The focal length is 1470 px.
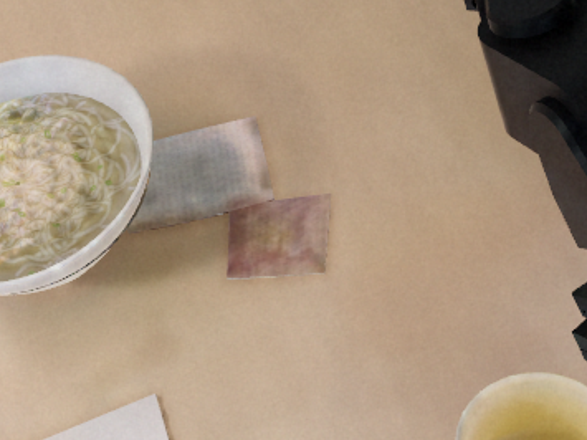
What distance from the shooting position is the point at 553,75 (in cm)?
68.9

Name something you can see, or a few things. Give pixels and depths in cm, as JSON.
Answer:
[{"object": "small grey-white paper slip", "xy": [229, 167], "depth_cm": 114.3}, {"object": "pinkish brown paper slip", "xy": [288, 230], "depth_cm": 109.6}]

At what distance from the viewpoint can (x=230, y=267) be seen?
108.6 centimetres

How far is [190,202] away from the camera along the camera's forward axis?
1.129 metres

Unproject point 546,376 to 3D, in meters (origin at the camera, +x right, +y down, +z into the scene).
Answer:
(0.152, 0.094, 0.880)

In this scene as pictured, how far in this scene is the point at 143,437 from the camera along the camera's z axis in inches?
39.85

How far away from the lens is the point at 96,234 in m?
1.029

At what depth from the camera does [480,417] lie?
35.25 inches

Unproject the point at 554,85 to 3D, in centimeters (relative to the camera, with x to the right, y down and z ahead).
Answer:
(12.1, -6.2, 68.3)

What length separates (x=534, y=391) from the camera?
89.5cm

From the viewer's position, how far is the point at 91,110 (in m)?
1.100
